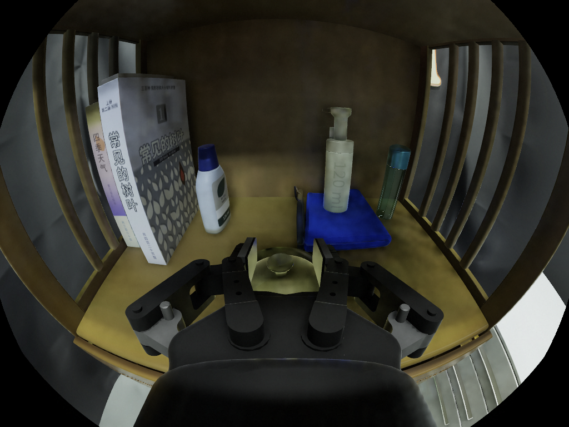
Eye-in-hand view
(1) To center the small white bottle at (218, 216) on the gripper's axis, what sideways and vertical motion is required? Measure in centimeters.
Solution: To center the small white bottle at (218, 216) on the tool axis, the gripper moves 10.3 cm left and 1.4 cm down.
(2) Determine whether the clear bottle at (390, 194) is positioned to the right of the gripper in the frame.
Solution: Yes.
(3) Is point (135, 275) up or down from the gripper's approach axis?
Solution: For pointing at point (135, 275), the required vertical shift in the tool frame is down.
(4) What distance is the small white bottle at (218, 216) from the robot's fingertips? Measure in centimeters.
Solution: The distance from the fingertips to the small white bottle at (218, 216) is 18.4 cm.
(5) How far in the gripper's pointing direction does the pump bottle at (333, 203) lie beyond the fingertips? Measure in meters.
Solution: In the pointing direction, the distance still to close between the jaws and the pump bottle at (333, 203) is 0.197 m.
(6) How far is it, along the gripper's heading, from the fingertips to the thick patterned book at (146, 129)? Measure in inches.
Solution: Along where the gripper points, the separation between its tips and the thick patterned book at (146, 129) is 2.7 in.
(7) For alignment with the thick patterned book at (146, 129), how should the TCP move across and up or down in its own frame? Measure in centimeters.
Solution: The in-plane displacement from the gripper axis to the thick patterned book at (146, 129) amounts to 16.6 cm left and 11.7 cm up.
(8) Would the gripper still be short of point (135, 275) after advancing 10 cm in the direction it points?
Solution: No.
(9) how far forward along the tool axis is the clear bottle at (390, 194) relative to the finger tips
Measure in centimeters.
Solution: The axial distance from the jaws to the clear bottle at (390, 194) is 18.3 cm.
